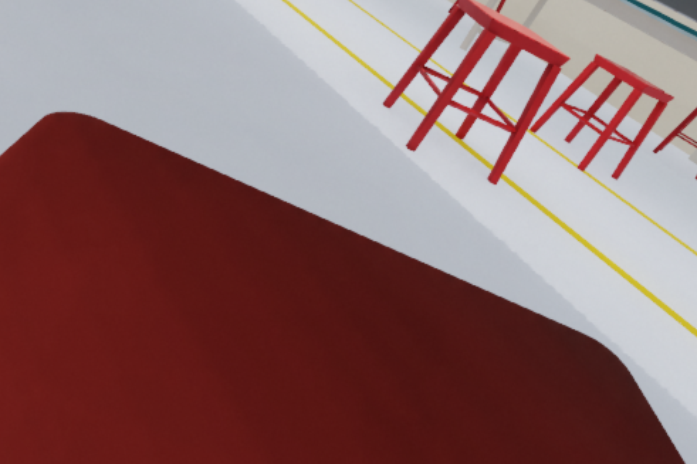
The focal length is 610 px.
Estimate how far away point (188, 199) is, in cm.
24.4
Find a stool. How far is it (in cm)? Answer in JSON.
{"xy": [528, 40], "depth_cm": 178.2}
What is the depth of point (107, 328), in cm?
17.1
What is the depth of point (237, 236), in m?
0.238
